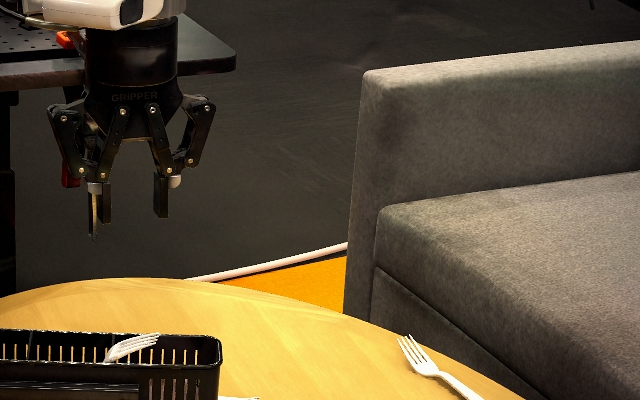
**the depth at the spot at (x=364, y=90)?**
The camera's distance to the spot at (x=364, y=90) comes out to 2.29 metres.

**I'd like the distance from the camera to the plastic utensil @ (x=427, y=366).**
From the lens, the plastic utensil @ (x=427, y=366) is about 1.58 metres away.

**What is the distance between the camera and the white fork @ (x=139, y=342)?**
The camera is separated from the white fork @ (x=139, y=342) by 1.32 metres.

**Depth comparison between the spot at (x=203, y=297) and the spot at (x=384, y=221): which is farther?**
Of the two, the spot at (x=203, y=297) and the spot at (x=384, y=221), the farther is the spot at (x=384, y=221).

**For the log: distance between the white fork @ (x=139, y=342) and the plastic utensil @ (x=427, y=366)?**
The segment joining the white fork @ (x=139, y=342) and the plastic utensil @ (x=427, y=366) has a length of 0.37 metres.

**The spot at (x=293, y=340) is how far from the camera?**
The z-distance from the camera to the spot at (x=293, y=340) is 1.62 metres.

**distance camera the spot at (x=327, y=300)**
The spot at (x=327, y=300) is at a depth of 2.96 metres.

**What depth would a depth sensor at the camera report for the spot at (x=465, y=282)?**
Seen from the camera, the spot at (x=465, y=282) lies at a depth of 2.12 metres.

